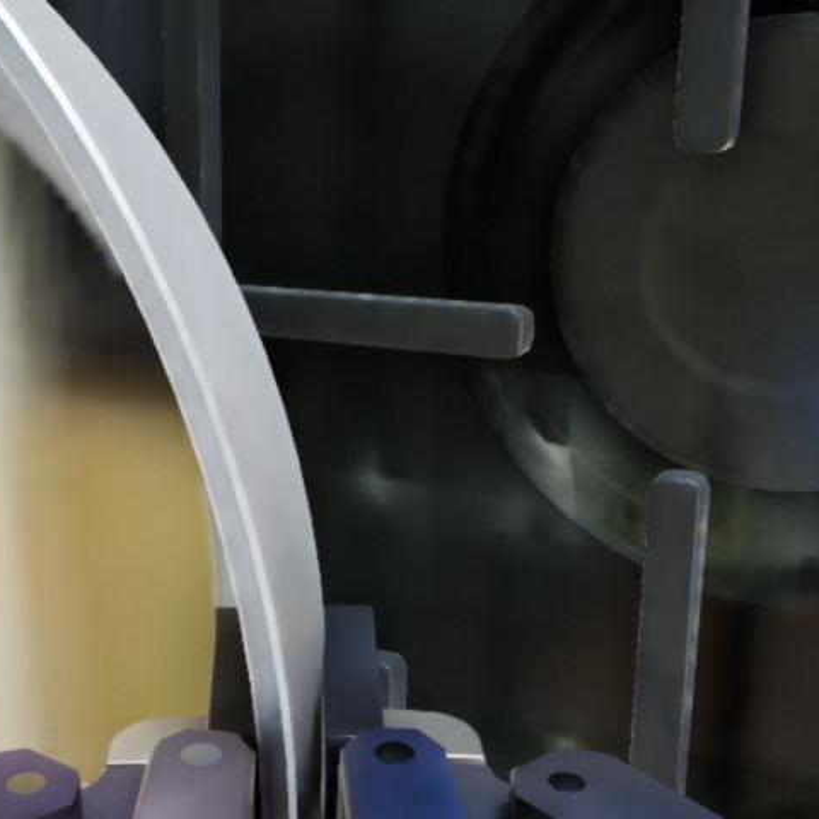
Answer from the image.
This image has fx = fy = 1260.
[request] Identify whether the stove grate @ <664, 620> is left or right of the gripper in the image.
[reply] right
[request] Would a 20 mm advance of the TCP along its approach vector fall short of the stove grate @ <664, 620>?
[reply] yes
